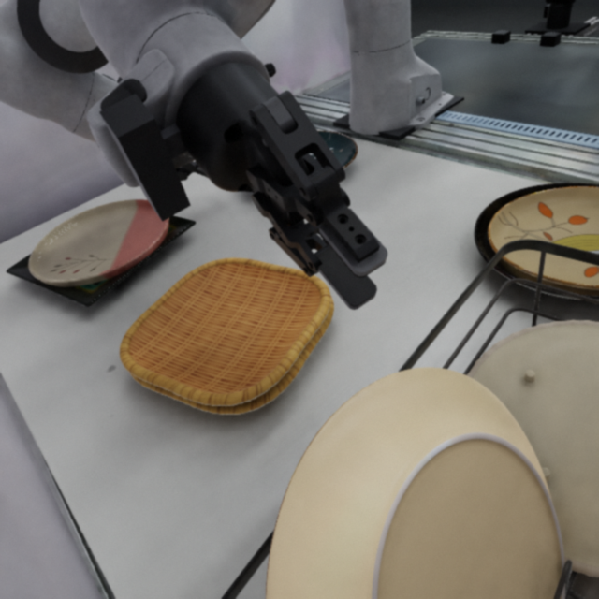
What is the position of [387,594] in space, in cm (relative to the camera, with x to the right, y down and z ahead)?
(3.6, 12.2, 19.5)

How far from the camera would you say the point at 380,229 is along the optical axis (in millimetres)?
659

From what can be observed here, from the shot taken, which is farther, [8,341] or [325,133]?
[325,133]

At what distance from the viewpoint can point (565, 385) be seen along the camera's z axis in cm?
33.5

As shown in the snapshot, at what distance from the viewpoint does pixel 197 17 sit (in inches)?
12.69

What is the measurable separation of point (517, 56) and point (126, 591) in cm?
122.7

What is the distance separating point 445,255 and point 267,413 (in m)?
0.301

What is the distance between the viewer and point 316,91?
114.4 cm

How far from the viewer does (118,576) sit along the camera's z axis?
1.189ft

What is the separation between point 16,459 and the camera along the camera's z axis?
416 millimetres

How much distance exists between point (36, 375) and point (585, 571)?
55.6 centimetres

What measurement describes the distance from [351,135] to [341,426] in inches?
32.92

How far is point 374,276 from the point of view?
583 millimetres

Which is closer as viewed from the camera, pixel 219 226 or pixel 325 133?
pixel 219 226

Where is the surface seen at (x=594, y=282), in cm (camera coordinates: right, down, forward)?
(30.0, -1.8, 48.0)

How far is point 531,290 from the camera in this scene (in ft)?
1.698

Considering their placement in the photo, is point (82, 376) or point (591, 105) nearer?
point (82, 376)
